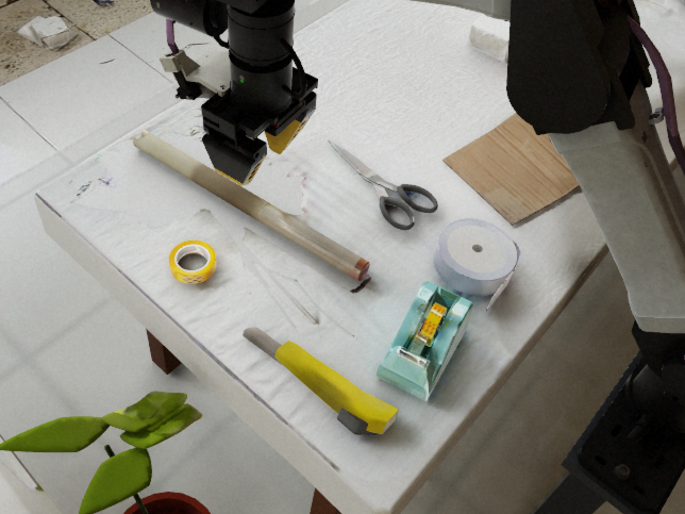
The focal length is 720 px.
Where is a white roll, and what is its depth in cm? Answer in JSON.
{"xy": [475, 269], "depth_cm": 73.6}
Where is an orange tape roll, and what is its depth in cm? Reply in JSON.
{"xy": [187, 275], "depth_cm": 73.0}
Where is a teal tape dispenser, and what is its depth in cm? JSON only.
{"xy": [433, 343], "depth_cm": 69.6}
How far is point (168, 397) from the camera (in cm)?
68.0
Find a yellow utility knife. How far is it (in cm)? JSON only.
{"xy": [323, 381], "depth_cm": 65.0}
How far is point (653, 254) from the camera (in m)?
0.521
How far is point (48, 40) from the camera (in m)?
1.641
